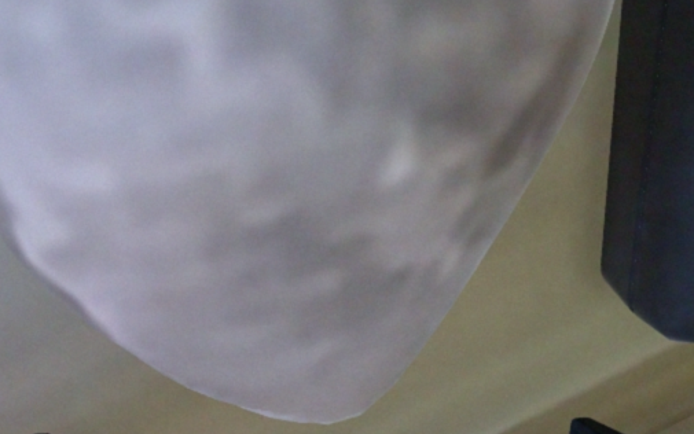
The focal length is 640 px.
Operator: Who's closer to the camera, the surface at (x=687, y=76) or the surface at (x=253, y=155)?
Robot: Checking the surface at (x=687, y=76) against the surface at (x=253, y=155), the one with less depth is the surface at (x=253, y=155).
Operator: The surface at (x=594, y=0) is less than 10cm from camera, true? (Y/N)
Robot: Y
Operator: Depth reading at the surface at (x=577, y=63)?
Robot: As far as I can tell, the surface at (x=577, y=63) is 8.7cm from the camera.
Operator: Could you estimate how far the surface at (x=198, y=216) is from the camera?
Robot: The surface at (x=198, y=216) appears at a camera distance of 8.3cm.
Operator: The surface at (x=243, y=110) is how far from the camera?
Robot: From the viewpoint of this photo, the surface at (x=243, y=110) is 7.3cm away.
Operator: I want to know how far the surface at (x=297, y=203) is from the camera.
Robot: The surface at (x=297, y=203) has a depth from the camera of 8.4cm.
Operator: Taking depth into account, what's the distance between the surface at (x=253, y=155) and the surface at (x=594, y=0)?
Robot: Measured point to point, the surface at (x=253, y=155) and the surface at (x=594, y=0) are 4.7cm apart.
